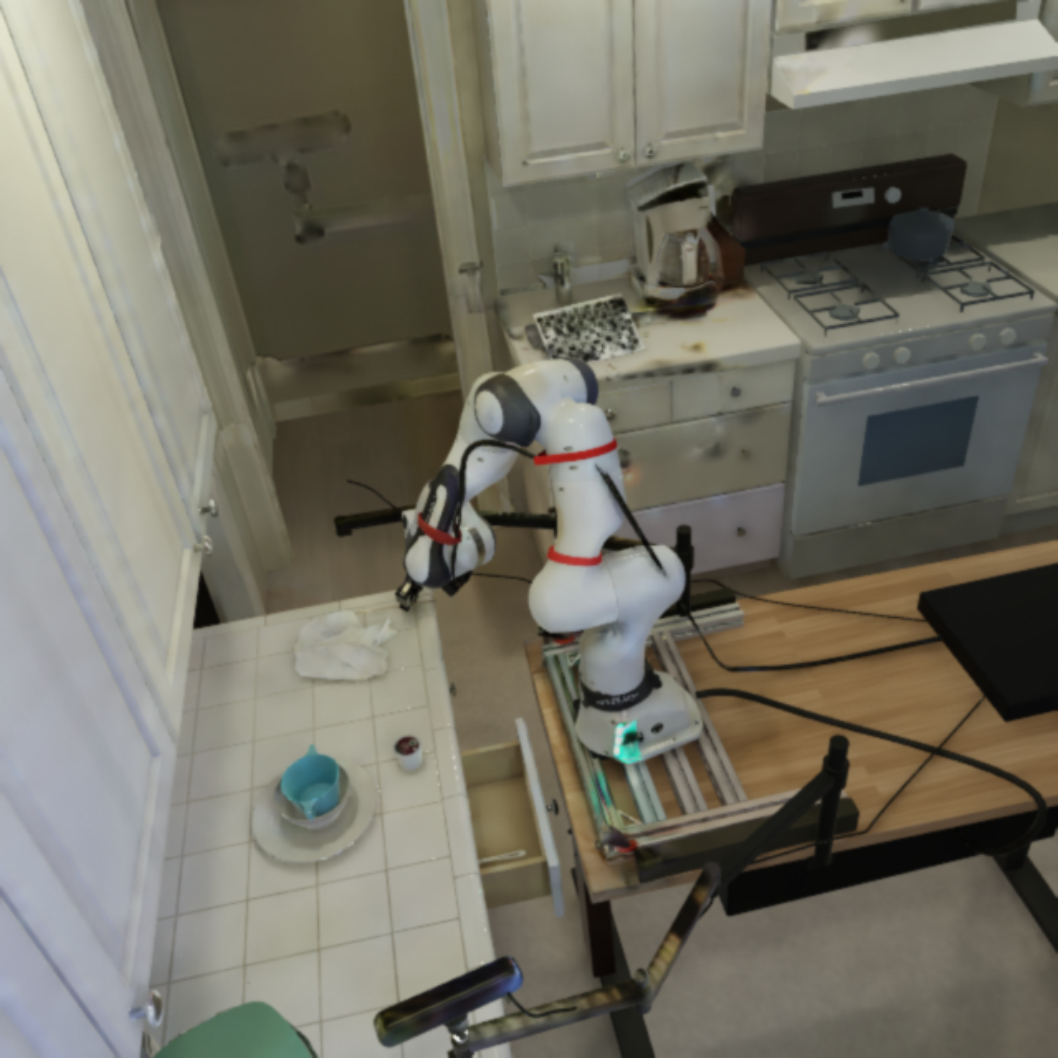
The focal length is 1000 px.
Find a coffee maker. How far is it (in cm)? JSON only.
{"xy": [676, 205], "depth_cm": 301.3}
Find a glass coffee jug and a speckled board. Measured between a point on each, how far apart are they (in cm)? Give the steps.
Glass coffee jug: pixel (675, 263), depth ≈ 309.9 cm
Speckled board: pixel (607, 331), depth ≈ 295.3 cm
Gap across the image ≈ 32.4 cm
Depth gap = 309.9 - 295.3 = 14.6 cm
Straight-line distance = sqrt(gap across the image^2 + depth gap^2) = sqrt(32.4^2 + 14.6^2) = 35.5 cm
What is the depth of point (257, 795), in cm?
175.7
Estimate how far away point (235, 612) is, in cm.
332.5
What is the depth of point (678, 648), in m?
2.03
